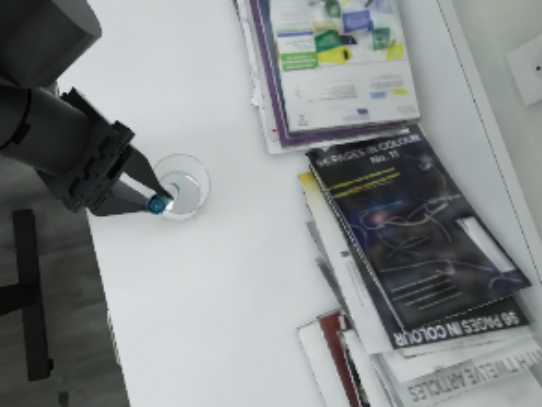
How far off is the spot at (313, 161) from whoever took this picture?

23.3 in

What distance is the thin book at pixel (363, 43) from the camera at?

24.3 in

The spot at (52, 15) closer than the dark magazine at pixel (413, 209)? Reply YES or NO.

YES

